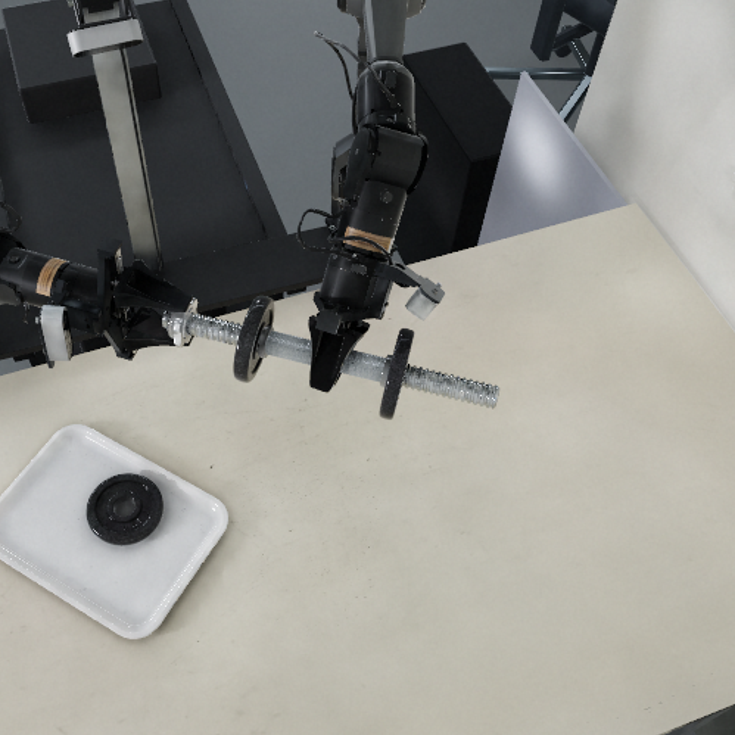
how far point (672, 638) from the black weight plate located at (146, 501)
63.7 cm

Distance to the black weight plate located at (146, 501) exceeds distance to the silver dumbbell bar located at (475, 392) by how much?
18.9 cm

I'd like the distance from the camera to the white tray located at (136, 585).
102.4 cm

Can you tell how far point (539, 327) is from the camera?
129.4 cm

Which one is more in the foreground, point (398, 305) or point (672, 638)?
point (672, 638)

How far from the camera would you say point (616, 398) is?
123.3 cm

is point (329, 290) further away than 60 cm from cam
yes

